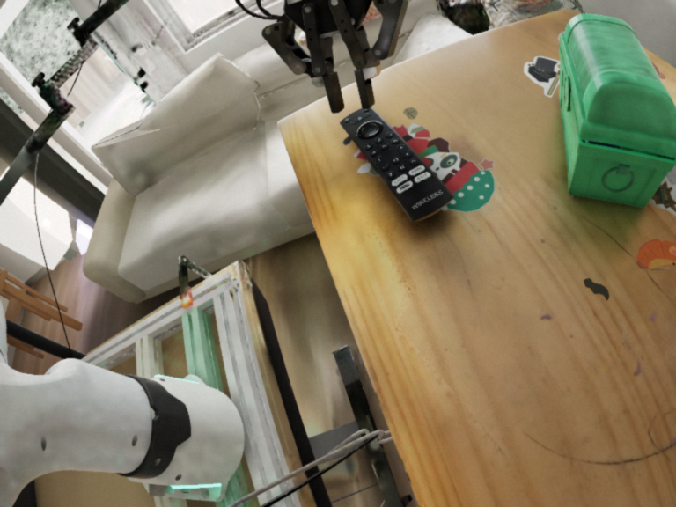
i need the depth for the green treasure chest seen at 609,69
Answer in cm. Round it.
14
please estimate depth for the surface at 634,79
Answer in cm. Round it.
13
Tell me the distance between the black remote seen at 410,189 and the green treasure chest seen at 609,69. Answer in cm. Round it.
17
